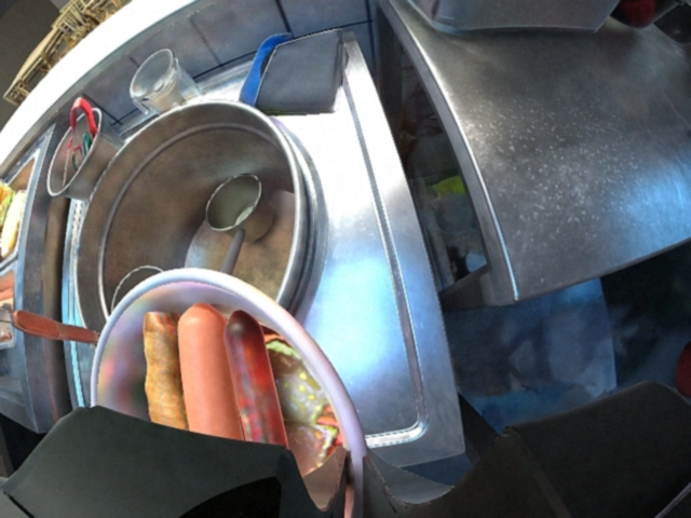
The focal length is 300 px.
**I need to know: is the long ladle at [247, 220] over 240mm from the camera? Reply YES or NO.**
YES.

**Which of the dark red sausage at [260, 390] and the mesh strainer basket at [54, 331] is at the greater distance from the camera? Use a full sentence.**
Checking the dark red sausage at [260, 390] against the mesh strainer basket at [54, 331], the farther from the camera turns out to be the mesh strainer basket.

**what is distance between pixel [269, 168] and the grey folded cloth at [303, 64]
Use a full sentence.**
The estimated distance from the grey folded cloth at [303, 64] to pixel [269, 168] is 225mm.

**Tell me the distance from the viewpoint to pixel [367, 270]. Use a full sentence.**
The estimated depth of pixel [367, 270] from the camera is 319mm.

